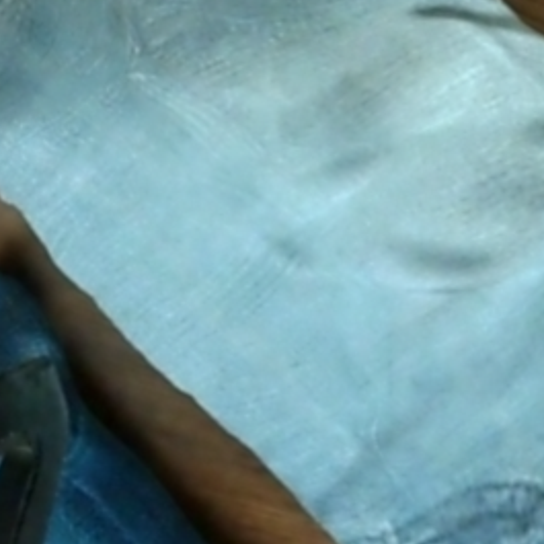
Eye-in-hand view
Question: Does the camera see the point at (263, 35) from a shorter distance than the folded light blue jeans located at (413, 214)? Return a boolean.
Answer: True

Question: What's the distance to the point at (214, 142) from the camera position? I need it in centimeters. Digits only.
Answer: 14.4

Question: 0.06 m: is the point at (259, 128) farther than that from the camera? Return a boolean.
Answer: True

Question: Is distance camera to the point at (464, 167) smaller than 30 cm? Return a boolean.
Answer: True

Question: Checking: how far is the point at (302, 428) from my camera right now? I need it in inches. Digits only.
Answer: 7.1

